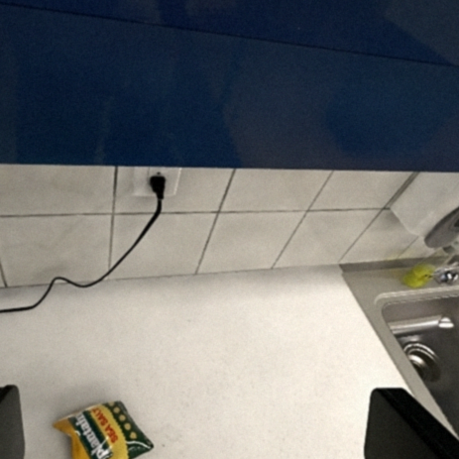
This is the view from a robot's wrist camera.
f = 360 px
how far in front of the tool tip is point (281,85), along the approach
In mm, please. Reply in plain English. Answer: Approx. 48 mm.
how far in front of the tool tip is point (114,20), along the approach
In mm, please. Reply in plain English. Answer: Approx. 21 mm.
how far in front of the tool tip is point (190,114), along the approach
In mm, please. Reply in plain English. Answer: Approx. 47 mm.
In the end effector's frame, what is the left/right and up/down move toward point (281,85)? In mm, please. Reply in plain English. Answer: That's 32 mm right and 91 mm up.
